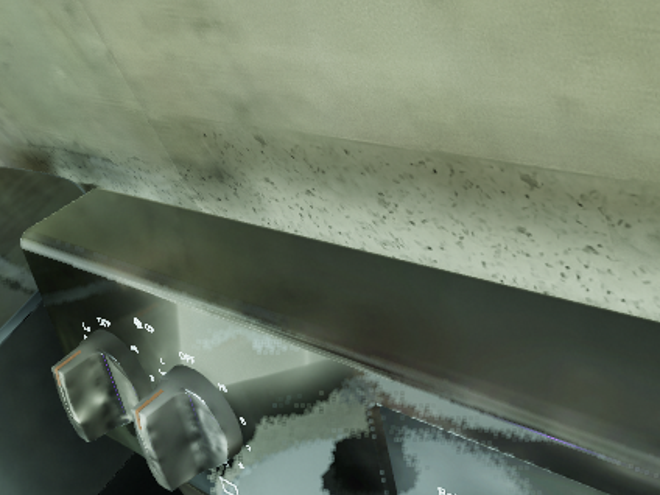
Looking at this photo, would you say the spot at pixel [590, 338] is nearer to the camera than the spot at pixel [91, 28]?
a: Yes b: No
a
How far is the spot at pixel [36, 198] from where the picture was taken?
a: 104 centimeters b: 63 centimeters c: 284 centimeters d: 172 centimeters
b
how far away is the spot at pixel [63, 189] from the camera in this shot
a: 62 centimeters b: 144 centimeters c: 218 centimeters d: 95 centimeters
a
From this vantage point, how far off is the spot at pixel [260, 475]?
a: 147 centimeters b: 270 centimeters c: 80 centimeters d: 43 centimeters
d
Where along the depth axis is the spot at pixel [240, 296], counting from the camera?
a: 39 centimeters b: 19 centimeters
a
